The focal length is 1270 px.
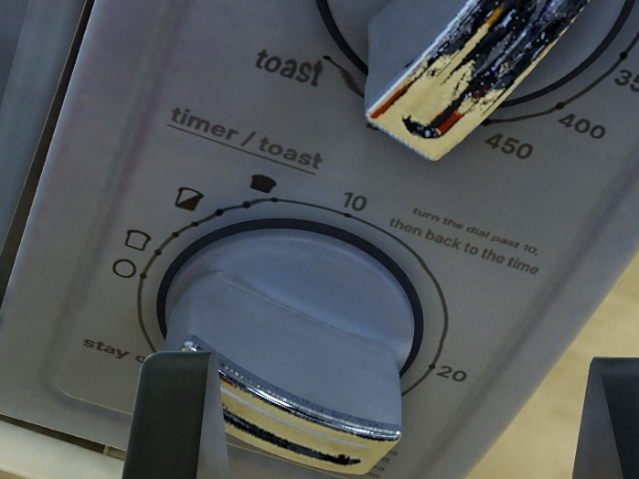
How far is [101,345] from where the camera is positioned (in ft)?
0.623

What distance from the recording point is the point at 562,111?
15.7 centimetres

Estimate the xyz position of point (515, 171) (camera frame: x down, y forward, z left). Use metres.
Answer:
(-0.009, 0.163, -0.025)

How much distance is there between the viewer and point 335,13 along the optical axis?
0.148 meters

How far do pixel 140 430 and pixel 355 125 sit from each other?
5.9 cm

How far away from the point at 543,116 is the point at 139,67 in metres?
0.050

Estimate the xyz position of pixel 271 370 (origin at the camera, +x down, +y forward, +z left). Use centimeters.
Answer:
(1.7, 16.6, 0.6)

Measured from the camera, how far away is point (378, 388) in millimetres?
175

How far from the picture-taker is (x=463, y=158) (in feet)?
0.532

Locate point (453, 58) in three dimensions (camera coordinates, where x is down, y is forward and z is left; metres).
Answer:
(-0.018, 0.129, -0.014)

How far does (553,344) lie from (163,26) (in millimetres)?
72

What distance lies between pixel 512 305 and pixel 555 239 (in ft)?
0.043

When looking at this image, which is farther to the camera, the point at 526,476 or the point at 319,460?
the point at 526,476

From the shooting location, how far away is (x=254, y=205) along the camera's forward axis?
169 millimetres

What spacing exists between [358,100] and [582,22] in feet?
0.095

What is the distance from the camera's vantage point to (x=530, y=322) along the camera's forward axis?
18.0cm

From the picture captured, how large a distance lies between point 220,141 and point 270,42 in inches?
0.63

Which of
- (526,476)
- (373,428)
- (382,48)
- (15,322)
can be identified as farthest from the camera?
(526,476)

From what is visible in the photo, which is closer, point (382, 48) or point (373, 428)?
point (382, 48)

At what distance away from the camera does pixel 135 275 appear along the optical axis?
0.587 ft

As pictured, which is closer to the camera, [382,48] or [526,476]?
[382,48]

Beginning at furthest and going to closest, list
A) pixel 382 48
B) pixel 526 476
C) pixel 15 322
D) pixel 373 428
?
1. pixel 526 476
2. pixel 15 322
3. pixel 373 428
4. pixel 382 48

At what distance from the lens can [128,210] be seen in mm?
171
